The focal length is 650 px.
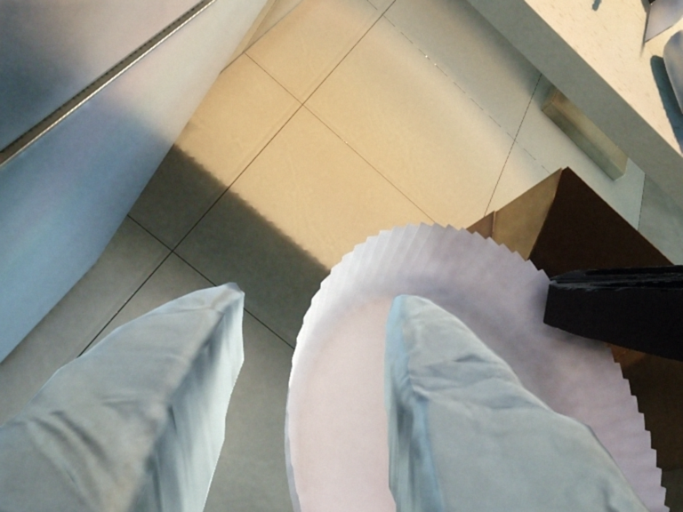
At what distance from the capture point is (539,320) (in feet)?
0.572

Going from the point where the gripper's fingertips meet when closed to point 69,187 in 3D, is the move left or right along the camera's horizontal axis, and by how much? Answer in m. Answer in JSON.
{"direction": "left", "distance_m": 0.205}

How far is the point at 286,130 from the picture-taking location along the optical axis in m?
1.602

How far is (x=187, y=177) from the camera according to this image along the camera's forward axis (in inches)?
54.06

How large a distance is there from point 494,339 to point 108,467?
14.0cm

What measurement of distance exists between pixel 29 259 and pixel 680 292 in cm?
55.1

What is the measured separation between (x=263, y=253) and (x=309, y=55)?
0.672 m

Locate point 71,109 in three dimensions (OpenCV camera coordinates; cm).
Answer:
(-15.1, -8.2, 36.2)

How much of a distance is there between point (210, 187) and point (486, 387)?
1.380 m

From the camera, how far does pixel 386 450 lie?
0.454ft

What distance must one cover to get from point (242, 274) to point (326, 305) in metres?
1.218

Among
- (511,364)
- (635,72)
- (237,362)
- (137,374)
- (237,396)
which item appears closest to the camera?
(137,374)

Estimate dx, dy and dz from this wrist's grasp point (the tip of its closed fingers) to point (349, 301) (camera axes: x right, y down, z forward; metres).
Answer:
(0.006, 0.000, 0.063)

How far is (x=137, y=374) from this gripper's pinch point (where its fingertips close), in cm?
3.1

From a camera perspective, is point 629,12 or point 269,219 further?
point 269,219

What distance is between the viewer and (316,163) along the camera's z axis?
160.7 centimetres

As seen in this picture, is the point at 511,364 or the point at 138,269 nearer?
the point at 511,364

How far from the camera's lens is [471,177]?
1.947 metres

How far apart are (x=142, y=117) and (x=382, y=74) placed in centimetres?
147.3

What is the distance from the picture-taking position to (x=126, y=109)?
47.6cm

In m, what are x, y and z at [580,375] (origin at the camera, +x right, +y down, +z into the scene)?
(0.064, 0.032, 0.173)

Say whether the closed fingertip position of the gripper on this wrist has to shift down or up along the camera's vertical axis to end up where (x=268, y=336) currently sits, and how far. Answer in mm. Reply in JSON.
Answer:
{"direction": "down", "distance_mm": 152}

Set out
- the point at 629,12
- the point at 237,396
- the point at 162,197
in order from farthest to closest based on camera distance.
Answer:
the point at 162,197 → the point at 237,396 → the point at 629,12

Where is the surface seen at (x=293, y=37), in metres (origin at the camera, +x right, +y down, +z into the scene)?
(-0.130, -0.597, 1.778)

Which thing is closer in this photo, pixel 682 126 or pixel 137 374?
pixel 137 374

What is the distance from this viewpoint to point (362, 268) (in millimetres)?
147

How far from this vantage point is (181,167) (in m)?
1.377
